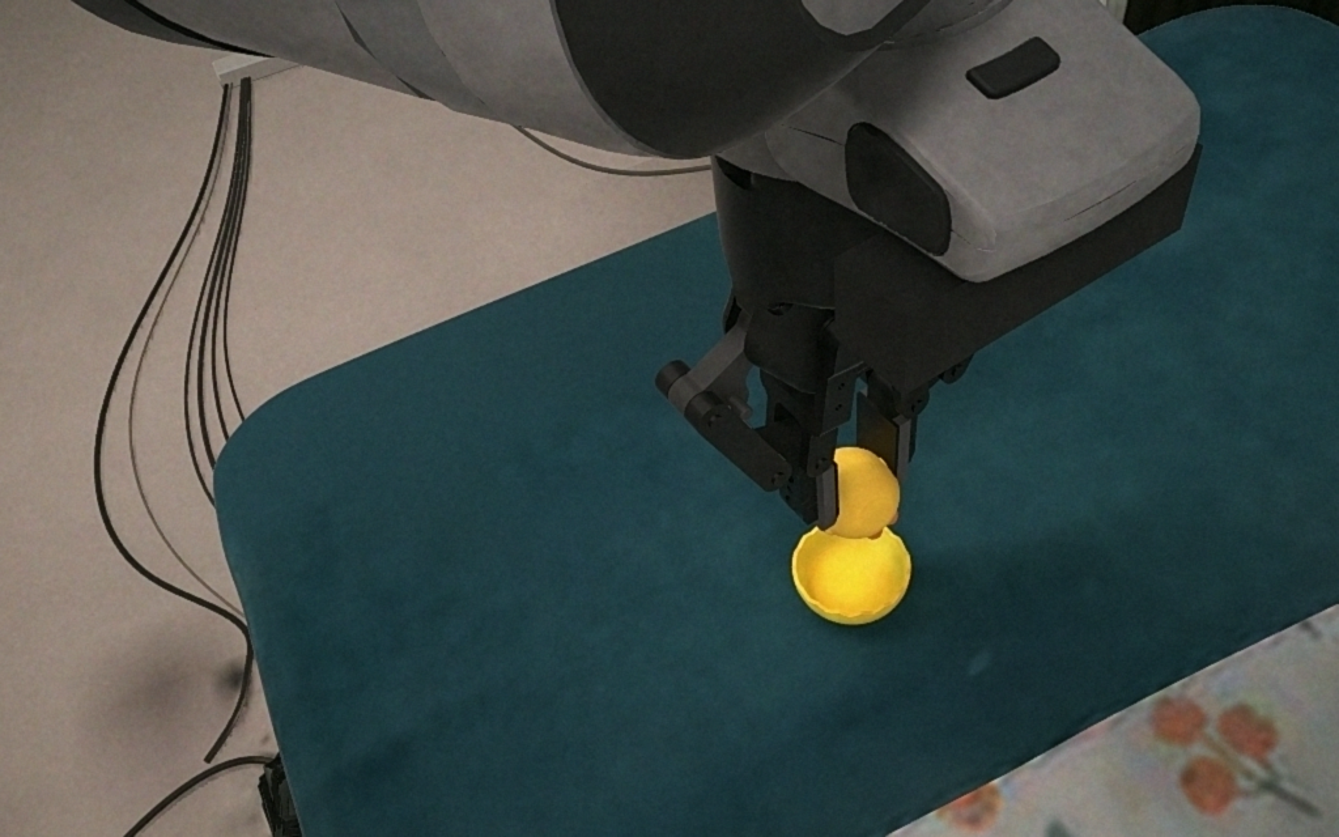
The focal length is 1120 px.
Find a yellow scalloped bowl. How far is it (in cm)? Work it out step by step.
Pixel: (837, 583)
Edge pixels: (794, 575), (909, 575)
Span in the image = 909 - 794 = 115 px
True span ≈ 4.6 cm
Distance from the camera = focal length * true span / span in the image = 1120 * 4.6 / 115 = 44.8 cm
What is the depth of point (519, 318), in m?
0.612
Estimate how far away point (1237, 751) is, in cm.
40.3
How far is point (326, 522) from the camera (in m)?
0.533
